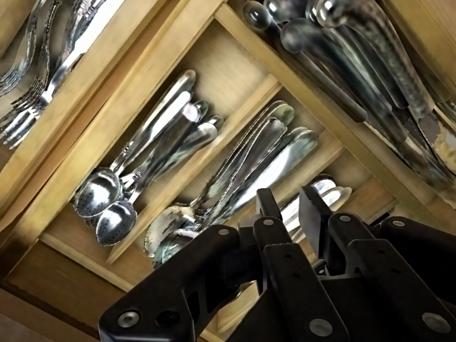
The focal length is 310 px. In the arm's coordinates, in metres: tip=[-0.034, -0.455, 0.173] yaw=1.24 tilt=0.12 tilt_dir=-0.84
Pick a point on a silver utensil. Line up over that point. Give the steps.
Silver utensil: at (290, 161)
Where the gripper would land: (267, 145)
Offset right in the image ~ 0.020 m
Offset up in the image ~ -0.014 m
Image right, in the arm's axes = (cos(yaw), sin(yaw)) = (cos(1.24), sin(1.24)) = (0.325, 0.946)
Image up, in the arm's axes = (-sin(yaw), cos(yaw)) = (-0.946, 0.325)
Move = offset right * image right + offset up * image up = 0.020 * (0.325, 0.946) + (-0.014) * (-0.946, 0.325) = (0.020, 0.014) m
Target = tip + move = (-0.034, -0.455) + (0.020, 0.014) = (-0.014, -0.441) m
Distance to move = sqrt(0.020**2 + 0.014**2) = 0.024 m
Lined up before the move (within 0.02 m)? 0.024 >= 0.02, so no
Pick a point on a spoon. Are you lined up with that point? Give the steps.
Spoon: at (181, 236)
Where the gripper would land: (267, 145)
Offset right in the image ~ -0.077 m
Offset up in the image ~ -0.087 m
Image right, in the arm's axes = (cos(yaw), sin(yaw)) = (cos(1.24), sin(1.24)) = (0.325, 0.946)
Image up, in the arm's axes = (-sin(yaw), cos(yaw)) = (-0.946, 0.325)
Move = offset right * image right + offset up * image up = -0.077 * (0.325, 0.946) + (-0.087) * (-0.946, 0.325) = (0.057, -0.101) m
Target = tip + move = (-0.034, -0.455) + (0.057, -0.101) = (0.023, -0.556) m
Distance to move = sqrt(0.057**2 + (-0.101)**2) = 0.116 m
Lined up (within 0.02 m)? 0.116 >= 0.02, so no
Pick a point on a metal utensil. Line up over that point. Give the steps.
Metal utensil: at (350, 15)
Where the gripper would land: (267, 145)
Offset right in the image ~ 0.037 m
Offset up in the image ~ 0.092 m
Image right, in the arm's axes = (cos(yaw), sin(yaw)) = (cos(1.24), sin(1.24)) = (0.325, 0.946)
Image up, in the arm's axes = (-sin(yaw), cos(yaw)) = (-0.946, 0.325)
Move = offset right * image right + offset up * image up = 0.037 * (0.325, 0.946) + 0.092 * (-0.946, 0.325) = (-0.075, 0.065) m
Target = tip + move = (-0.034, -0.455) + (-0.075, 0.065) = (-0.109, -0.390) m
Distance to move = sqrt((-0.075)**2 + 0.065**2) = 0.099 m
Lined up before the move (within 0.02 m)? 0.099 >= 0.02, so no
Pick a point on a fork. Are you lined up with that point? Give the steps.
Fork: at (42, 82)
Where the gripper would land: (267, 145)
Offset right in the image ~ -0.172 m
Offset up in the image ~ 0.054 m
Image right, in the arm's axes = (cos(yaw), sin(yaw)) = (cos(1.24), sin(1.24)) = (0.325, 0.946)
Image up, in the arm's axes = (-sin(yaw), cos(yaw)) = (-0.946, 0.325)
Move = offset right * image right + offset up * image up = -0.172 * (0.325, 0.946) + 0.054 * (-0.946, 0.325) = (-0.107, -0.145) m
Target = tip + move = (-0.034, -0.455) + (-0.107, -0.145) = (-0.141, -0.600) m
Distance to move = sqrt((-0.107)**2 + (-0.145)**2) = 0.180 m
Lined up (within 0.02 m)? 0.180 >= 0.02, so no
